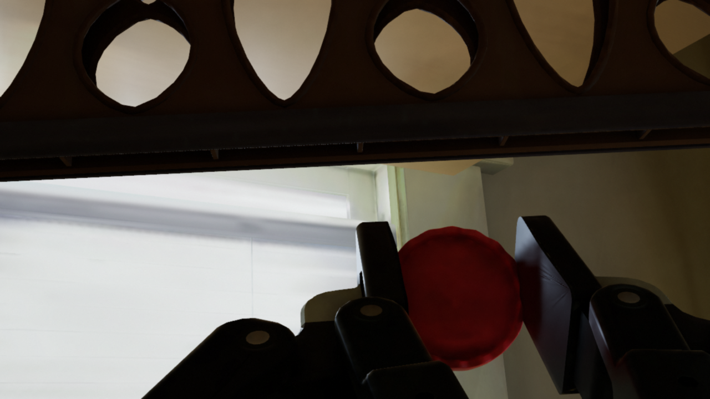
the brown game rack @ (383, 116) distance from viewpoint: 0.177 m
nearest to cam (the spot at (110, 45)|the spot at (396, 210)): The spot at (110, 45)
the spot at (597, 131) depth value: 0.179 m
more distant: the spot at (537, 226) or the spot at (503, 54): The spot at (503, 54)
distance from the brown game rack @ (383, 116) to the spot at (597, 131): 0.050 m
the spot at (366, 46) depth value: 0.185 m
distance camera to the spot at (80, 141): 0.173 m
